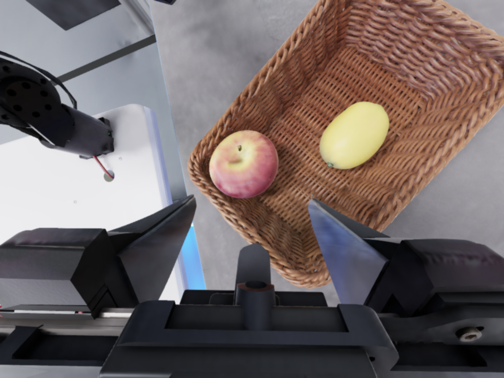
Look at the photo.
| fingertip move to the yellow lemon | right: 3.9 inches; up: 1.5 inches; forward: 2.3 inches |
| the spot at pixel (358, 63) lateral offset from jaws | right: 5.2 inches |
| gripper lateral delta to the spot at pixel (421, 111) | right: 7.9 inches |
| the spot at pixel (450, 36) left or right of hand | right |
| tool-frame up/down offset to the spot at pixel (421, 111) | up: 2.1 inches |
